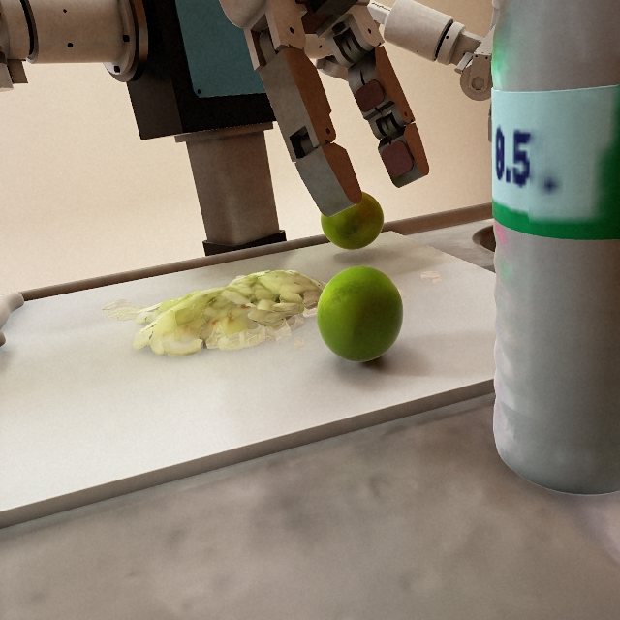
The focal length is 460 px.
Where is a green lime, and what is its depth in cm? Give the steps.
Pixel: (348, 316)
Edges: (360, 266), (360, 362)
Size in pixels = 362 - 266 = 96 px
Physical size ≈ 5.4 cm
Distance = focal length * physical size / size in pixels = 460 * 5.4 / 96 = 25.9 cm
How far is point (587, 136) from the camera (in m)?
0.125
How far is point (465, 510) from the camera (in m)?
0.179
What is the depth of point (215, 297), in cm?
35.1
